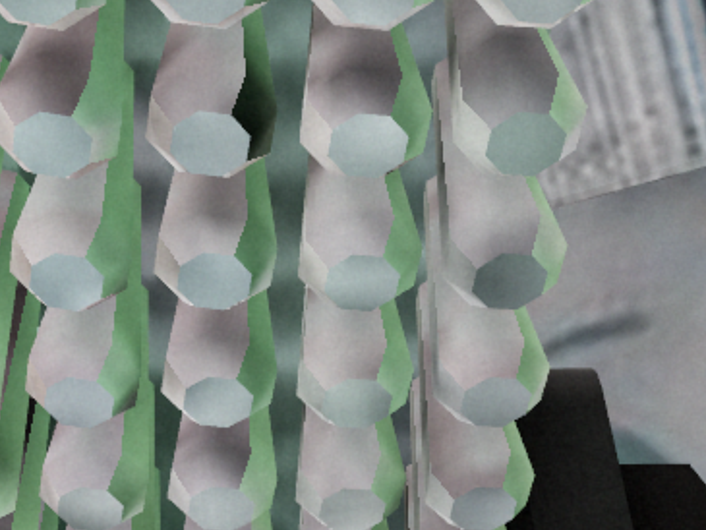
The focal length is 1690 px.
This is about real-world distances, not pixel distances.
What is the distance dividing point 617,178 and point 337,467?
8.7 cm

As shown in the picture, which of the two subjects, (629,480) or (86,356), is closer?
(86,356)

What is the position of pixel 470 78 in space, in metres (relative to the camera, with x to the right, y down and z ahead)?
(0.004, -0.007, 0.065)

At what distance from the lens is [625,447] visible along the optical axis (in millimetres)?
193

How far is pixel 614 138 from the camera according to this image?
15.5 centimetres

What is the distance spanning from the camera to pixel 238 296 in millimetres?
68

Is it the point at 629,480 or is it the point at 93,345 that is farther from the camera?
the point at 629,480

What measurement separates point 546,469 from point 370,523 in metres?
0.014

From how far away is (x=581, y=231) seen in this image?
17.3cm

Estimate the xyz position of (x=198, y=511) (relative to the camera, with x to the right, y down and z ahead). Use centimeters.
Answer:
(-0.7, 1.1, 7.7)

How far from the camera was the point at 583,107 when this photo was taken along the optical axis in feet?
0.212

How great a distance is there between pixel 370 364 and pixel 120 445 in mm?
13

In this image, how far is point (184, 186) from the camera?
70mm

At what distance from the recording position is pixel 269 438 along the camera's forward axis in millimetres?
79

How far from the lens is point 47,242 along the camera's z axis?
6.7 centimetres

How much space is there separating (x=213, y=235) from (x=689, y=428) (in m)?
0.133

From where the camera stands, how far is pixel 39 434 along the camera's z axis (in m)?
0.088

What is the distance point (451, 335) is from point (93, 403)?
0.62 inches

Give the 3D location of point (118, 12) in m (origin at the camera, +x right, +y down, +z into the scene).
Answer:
(-0.010, -0.010, 0.069)

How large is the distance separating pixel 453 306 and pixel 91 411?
0.016m
